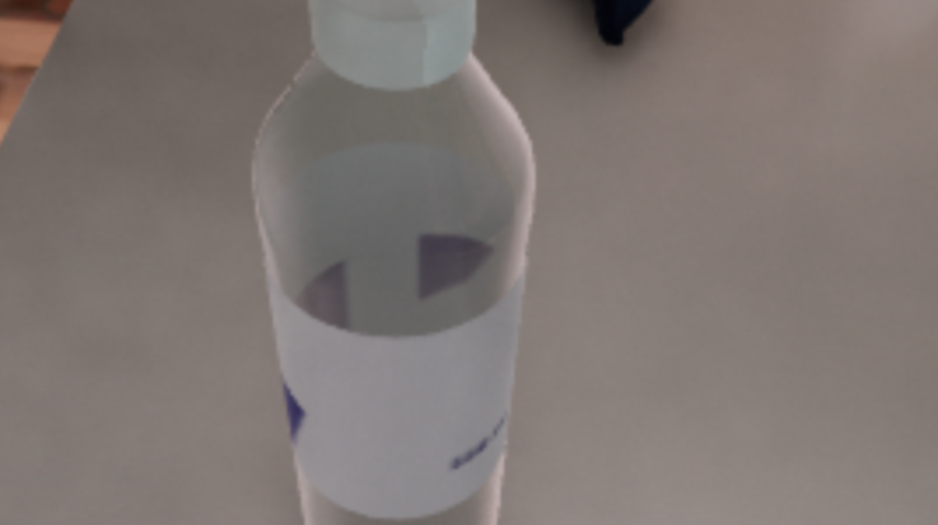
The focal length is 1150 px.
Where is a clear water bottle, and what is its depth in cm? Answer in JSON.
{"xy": [404, 519], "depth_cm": 31.2}
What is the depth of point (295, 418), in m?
0.294
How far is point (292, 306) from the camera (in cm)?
25.2
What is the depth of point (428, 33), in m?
0.206
